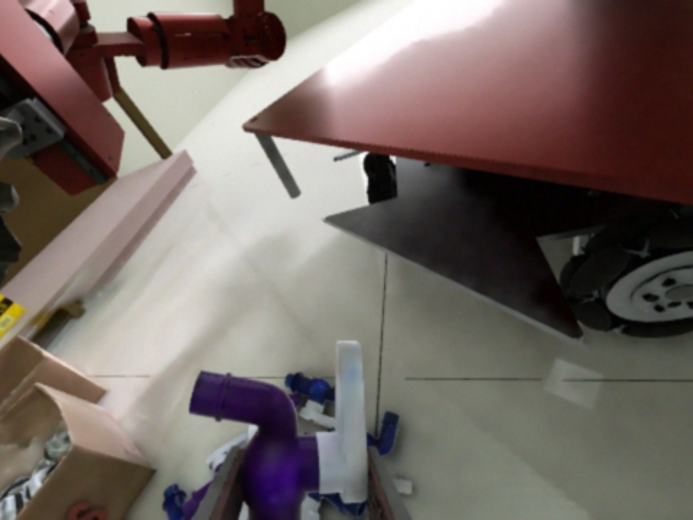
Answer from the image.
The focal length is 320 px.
[INFO] the blue tap located at [315, 386] forward distance from tips along the tool axis (mm): 263
[INFO] sideways offset of the blue tap located at [315, 386] from fingertips (mm; use signs: + is right): +11
